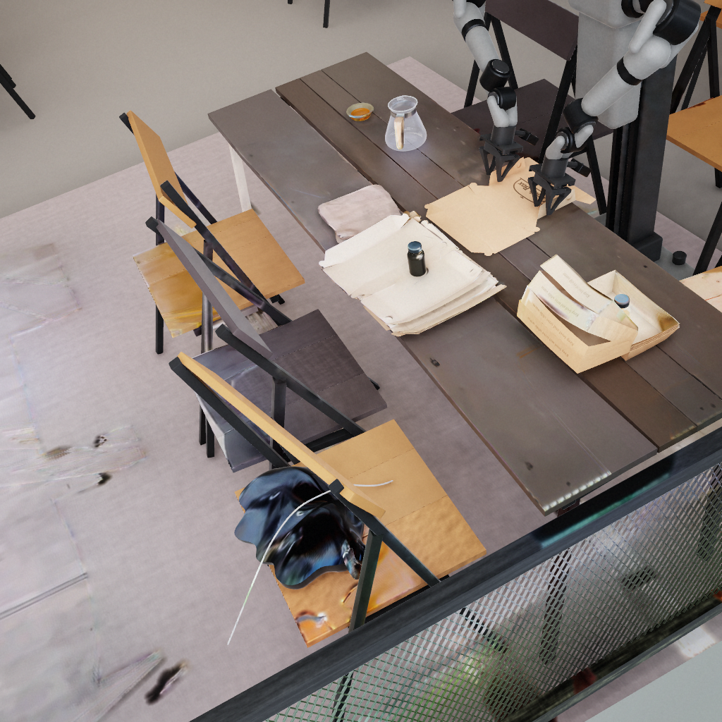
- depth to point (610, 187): 2.52 m.
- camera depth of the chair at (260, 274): 2.50 m.
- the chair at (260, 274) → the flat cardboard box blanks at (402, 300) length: 0.70 m.
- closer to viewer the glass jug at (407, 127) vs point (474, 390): Point (474, 390).
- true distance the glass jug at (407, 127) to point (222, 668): 1.50 m.
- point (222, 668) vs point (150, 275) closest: Point (222, 668).
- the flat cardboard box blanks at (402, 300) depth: 1.93 m.
